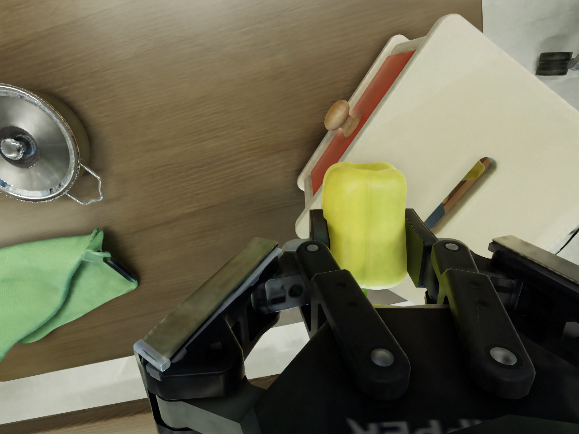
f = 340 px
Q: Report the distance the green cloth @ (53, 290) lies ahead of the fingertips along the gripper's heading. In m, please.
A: 0.139 m
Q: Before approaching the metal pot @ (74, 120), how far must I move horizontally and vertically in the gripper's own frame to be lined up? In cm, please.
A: Left: 22.3 cm, up: 3.0 cm
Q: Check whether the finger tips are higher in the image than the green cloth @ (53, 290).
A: Yes
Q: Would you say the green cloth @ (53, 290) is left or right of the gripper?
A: Left
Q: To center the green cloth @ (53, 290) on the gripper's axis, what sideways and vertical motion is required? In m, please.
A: Left: 0.291 m, down: 0.146 m
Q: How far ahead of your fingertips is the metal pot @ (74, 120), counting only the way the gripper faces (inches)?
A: 5.6 in
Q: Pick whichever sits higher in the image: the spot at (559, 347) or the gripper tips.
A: The gripper tips
